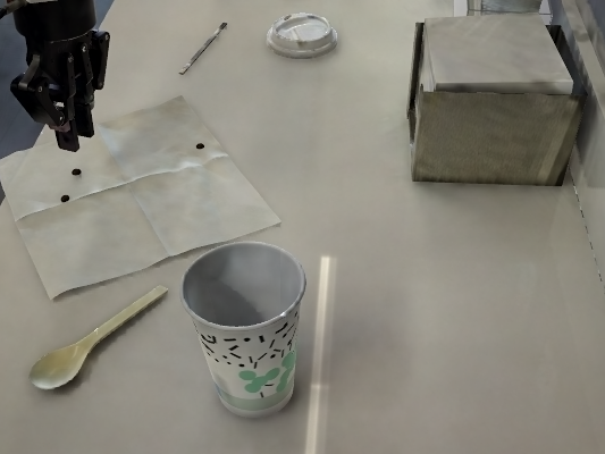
In the real scene, the paper coffee cup at [240, 307] and the rectangular container at [473, 139] are separated by 317 mm, point to point.
From the viewpoint of this photo, the paper coffee cup at [240, 307] is 635 mm away.
The distance between the lens and the rectangular container at [473, 139] is 803 mm.
The estimated depth of the white paper towel at [154, 208] from the camera is 805 mm.
The depth at the spoon at [51, 373] is 651 mm.
